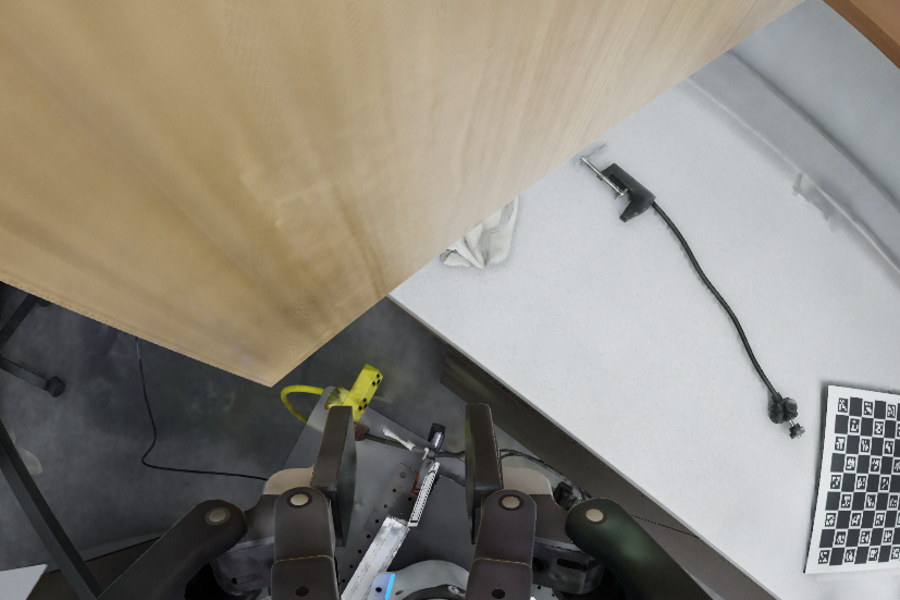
Prompt: Say whether the arm needs to shift left or right to align with the surface at column 249, row 328.
Response: left

Prompt: How big is the sideways gap from the hand to the surface at column 271, row 335, and which way?
Response: left: 5.1 centimeters

Prompt: From the wrist cam's point of view, where is the surface at column 350, row 228 relative to the gripper's aim, horizontally and vertically?
Response: left: 1.8 centimeters; up: 5.5 centimeters

Prompt: For the surface at column 249, row 328, give the up-or-down offset from the gripper's boresight in the wrist image.
Response: up: 2.5 centimeters

Prompt: What is the depth gap between the gripper fingertips and the surface at column 350, row 228, along the approach direction only?
Response: 2.7 centimeters

Prompt: Give the along-axis distance from the fingertip plane to the surface at column 271, row 335.
Response: 4.0 centimeters

